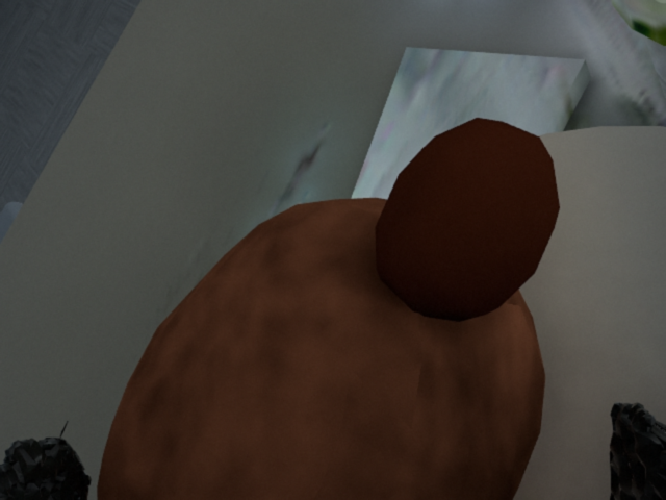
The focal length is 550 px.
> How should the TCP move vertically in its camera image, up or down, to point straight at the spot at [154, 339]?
up
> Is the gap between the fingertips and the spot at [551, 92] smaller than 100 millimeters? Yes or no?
no
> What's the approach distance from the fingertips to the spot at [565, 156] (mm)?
about 72 millimeters
